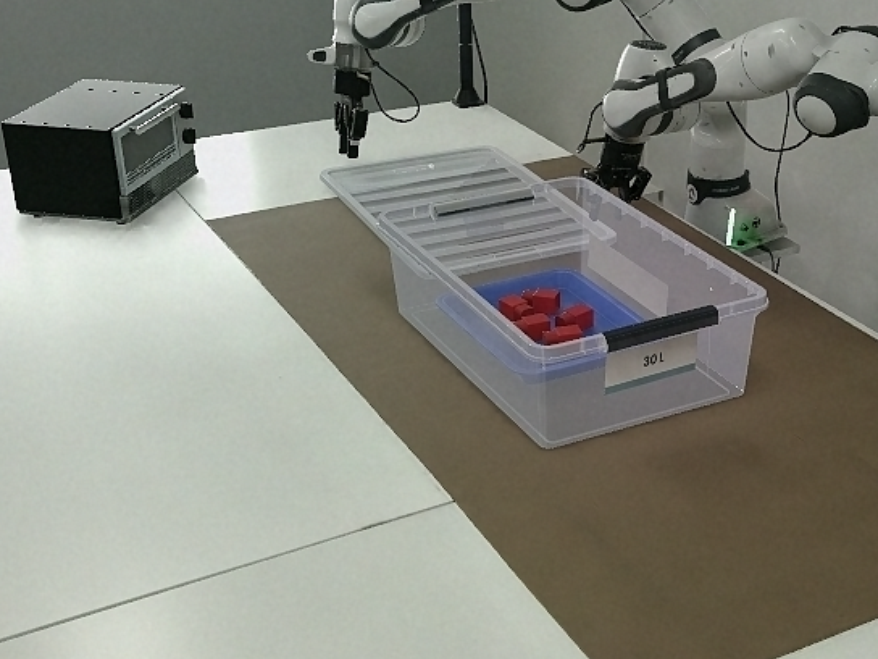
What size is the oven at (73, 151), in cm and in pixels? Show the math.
Real size ≈ 36.5 cm
Opposite edges: (6, 151), (195, 151)
Size in the image = 195 − 6 = 189 px
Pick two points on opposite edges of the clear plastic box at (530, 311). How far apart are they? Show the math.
Real size ≈ 47.4 cm
Opposite edges: (427, 340), (719, 261)
Size in the image = √((719 − 427)² + (340 − 261)²) = 302 px
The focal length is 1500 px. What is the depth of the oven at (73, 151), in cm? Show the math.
Depth = focal length × real size / size in the image = 1500 × 36.5 / 189 = 289.7 cm
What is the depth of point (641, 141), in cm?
268.5
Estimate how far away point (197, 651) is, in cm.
168.6
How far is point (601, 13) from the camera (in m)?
4.246
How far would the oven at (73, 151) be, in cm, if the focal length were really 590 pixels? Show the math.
Depth = focal length × real size / size in the image = 590 × 36.5 / 189 = 113.9 cm
